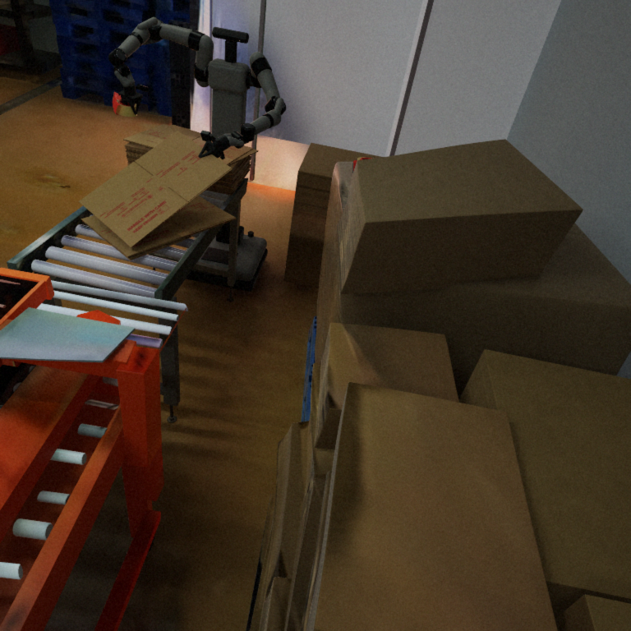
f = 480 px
Check the photo: how much farther is the point at x=510, y=255 than the point at x=541, y=507? I need it in centimeters.

52 centimeters

240 centimeters — is the flat rectangular panel at x=27, y=342 closer than that to the camera?

yes

The point at x=113, y=57 closer than the point at x=360, y=430?

no

